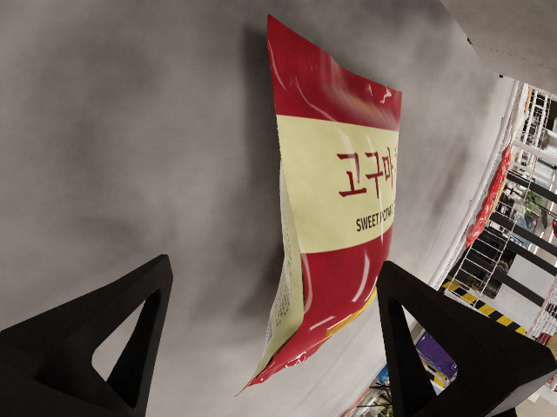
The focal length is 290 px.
### what sideways move puts the gripper in line with the white wire rack near (461,230)? I need it in cm. Number only. Count left as positive.
-26.1

### Determine whether the gripper is lined up with the point at (273,331) to a tolerance of 3 centimetres.
No

### Determine, in the wrist camera frame, whether the TCP must shift up or down to point straight at the point at (365,186).
up

### Sideways and up-down adjustment to point the claw at the point at (163,206)? I need it in cm. Number only. Use signs: + is left and down.
(4.9, -2.1)

### State the distance between the gripper fingertips and the red noodle packet near (478,219). I need it in cm. Number only.
43.5

### What's the lateral misalignment of the point at (365,186) relative to the jaws? I need it in cm. Number only. Count left as positive.
-4.3

### Along the approach vector, what's the offset from the TCP to the white wire rack near (461,230)? I need it in cm. Number only.
20.3

